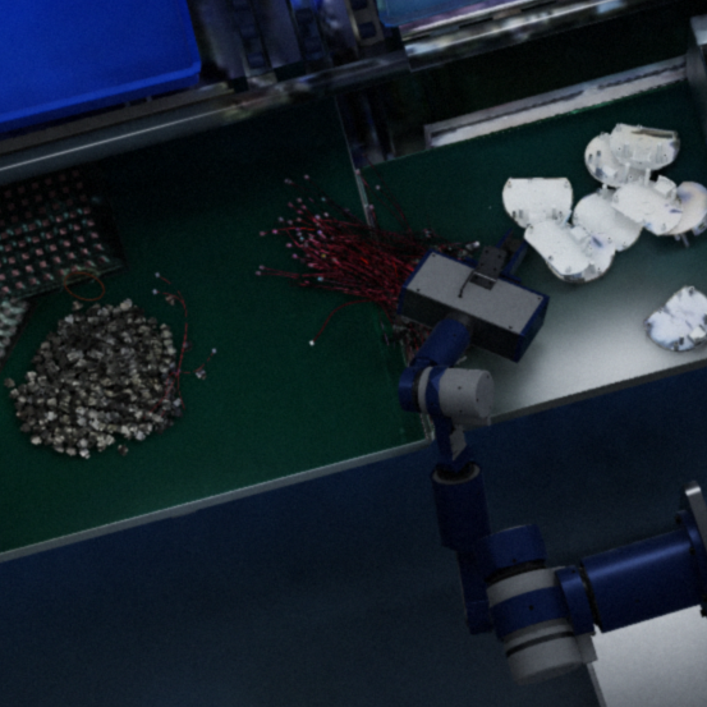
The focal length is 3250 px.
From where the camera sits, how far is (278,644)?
4.52m

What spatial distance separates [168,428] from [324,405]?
18.5cm

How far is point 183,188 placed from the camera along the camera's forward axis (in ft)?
12.88

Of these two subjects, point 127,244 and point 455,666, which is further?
point 455,666

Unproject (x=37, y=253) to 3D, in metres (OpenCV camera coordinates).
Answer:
(-0.378, -0.119, 3.895)

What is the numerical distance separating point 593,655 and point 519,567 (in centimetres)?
12.0

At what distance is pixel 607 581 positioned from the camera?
337.6 centimetres

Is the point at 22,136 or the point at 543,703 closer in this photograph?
the point at 22,136

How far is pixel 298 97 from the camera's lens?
3735 millimetres

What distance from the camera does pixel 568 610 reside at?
3.38 metres

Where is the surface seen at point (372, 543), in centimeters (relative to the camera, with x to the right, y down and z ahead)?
(2.7, 26.7, 456.5)

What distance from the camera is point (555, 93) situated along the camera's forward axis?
3940 mm

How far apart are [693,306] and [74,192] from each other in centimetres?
75.6

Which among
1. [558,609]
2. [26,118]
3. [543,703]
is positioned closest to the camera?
[558,609]

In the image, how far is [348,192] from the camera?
3.91 meters

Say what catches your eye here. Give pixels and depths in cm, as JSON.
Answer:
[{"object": "metal rail", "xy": [555, 100], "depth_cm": 394.1}]

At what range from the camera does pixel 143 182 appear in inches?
154.82
